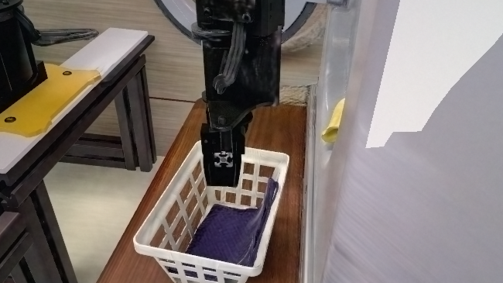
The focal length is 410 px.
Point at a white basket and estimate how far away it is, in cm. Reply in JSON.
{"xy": [139, 243], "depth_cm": 31.4}
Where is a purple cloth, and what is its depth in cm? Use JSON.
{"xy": [228, 228], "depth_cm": 39.9}
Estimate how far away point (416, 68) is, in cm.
17.1
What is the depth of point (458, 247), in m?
0.230
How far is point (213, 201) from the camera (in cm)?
43.8
